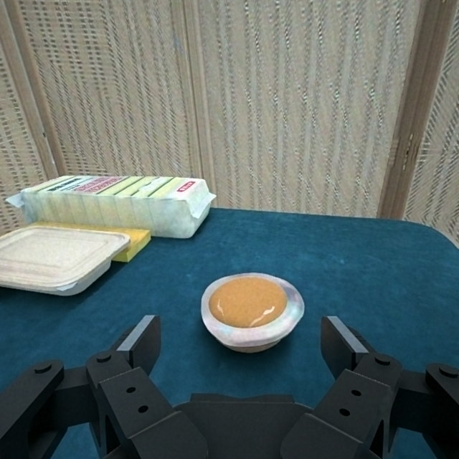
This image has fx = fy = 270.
The breadth of the round orange-brown disc at pixel column 225, row 306 is about 8.3 cm.
In the real scene, the round orange-brown disc at pixel column 225, row 306 and the food box at pixel column 54, row 270 are separated by 21.2 cm, point to point.
Between the round orange-brown disc at pixel column 225, row 306 and the food box at pixel column 54, row 270, the one closer to the camera is the round orange-brown disc.
